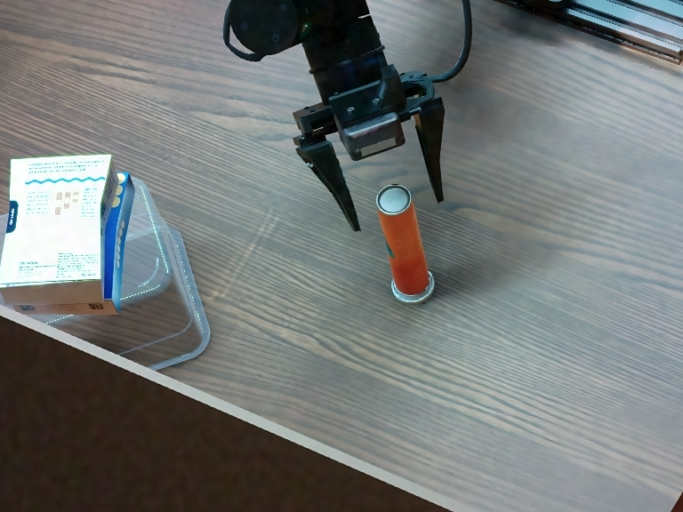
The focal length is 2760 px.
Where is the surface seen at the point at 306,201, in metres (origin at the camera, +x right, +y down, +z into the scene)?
(-0.029, -0.045, 2.280)

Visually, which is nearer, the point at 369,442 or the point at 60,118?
the point at 369,442

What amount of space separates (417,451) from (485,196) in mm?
237

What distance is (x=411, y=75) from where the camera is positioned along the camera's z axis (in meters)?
2.118

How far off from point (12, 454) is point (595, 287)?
31.64 inches

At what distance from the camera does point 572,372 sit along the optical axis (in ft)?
7.105

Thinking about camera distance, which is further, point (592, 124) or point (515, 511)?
point (592, 124)

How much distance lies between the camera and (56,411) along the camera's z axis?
4.587 feet

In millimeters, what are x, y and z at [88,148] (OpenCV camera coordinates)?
(-214, -90, 2336)

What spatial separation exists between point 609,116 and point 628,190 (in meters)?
0.075

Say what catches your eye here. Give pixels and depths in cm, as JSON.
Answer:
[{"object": "white medicine box", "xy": [84, 190], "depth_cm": 210.7}, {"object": "blue medicine box", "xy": [114, 220], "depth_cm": 213.8}, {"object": "orange tube", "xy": [398, 197], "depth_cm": 211.3}]

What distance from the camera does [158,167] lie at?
231.7 cm

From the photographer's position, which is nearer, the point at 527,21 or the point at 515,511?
the point at 515,511

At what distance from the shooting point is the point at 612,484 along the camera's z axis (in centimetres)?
211.2

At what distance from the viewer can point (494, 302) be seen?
2207 mm

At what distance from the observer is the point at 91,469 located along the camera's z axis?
1452mm

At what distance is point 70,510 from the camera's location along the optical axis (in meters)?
1.534

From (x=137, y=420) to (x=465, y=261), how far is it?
908 millimetres
